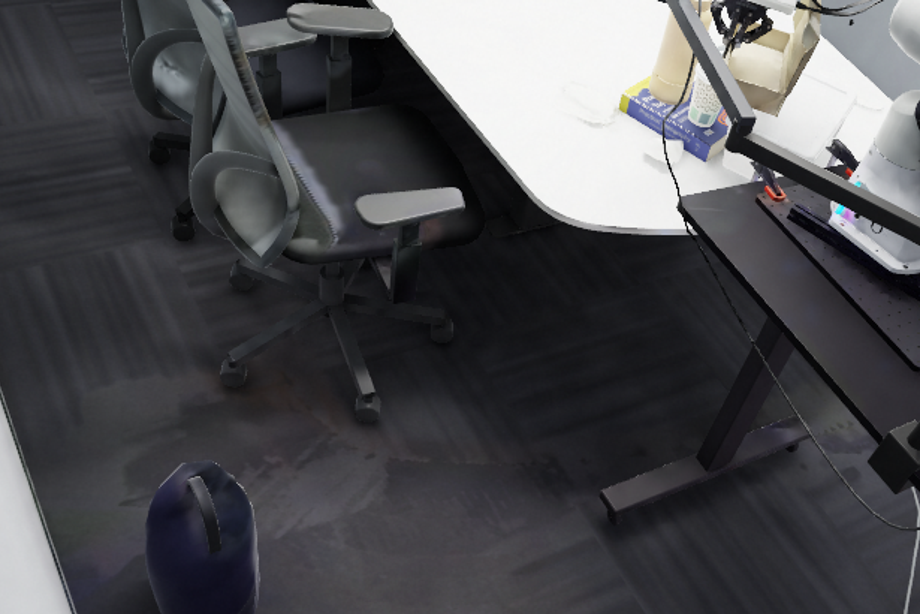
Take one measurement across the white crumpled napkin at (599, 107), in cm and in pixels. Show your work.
True size ~ 13.2 cm
Opposite edges: (564, 93), (619, 115)
Size in pixels = sqrt((619 - 564)**2 + (115 - 93)**2) = 59 px
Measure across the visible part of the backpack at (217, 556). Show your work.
True size ~ 20.0 cm
Opposite edges: (145, 562), (258, 554)
Size in pixels = sqrt((258 - 145)**2 + (562 - 554)**2) = 113 px
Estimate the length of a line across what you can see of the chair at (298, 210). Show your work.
True size ~ 61.9 cm
Opposite edges: (194, 211), (482, 209)
Size in pixels = sqrt((482 - 194)**2 + (211 - 209)**2) = 288 px
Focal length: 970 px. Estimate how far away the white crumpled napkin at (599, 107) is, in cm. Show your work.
Distance from the camera = focal length * true size / size in pixels = 970 * 13.2 / 59 = 217.0 cm
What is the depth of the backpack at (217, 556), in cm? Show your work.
Distance from the camera = focal length * true size / size in pixels = 970 * 20.0 / 113 = 171.7 cm
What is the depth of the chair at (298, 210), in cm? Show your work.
Distance from the camera = focal length * true size / size in pixels = 970 * 61.9 / 288 = 208.5 cm
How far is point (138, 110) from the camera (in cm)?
298.2
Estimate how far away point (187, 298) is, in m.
2.55
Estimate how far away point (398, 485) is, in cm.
231.8
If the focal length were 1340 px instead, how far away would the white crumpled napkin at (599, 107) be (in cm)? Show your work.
Distance from the camera = focal length * true size / size in pixels = 1340 * 13.2 / 59 = 299.8 cm
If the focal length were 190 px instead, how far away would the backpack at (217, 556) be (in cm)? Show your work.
Distance from the camera = focal length * true size / size in pixels = 190 * 20.0 / 113 = 33.6 cm
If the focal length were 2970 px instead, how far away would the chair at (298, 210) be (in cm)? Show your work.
Distance from the camera = focal length * true size / size in pixels = 2970 * 61.9 / 288 = 638.3 cm
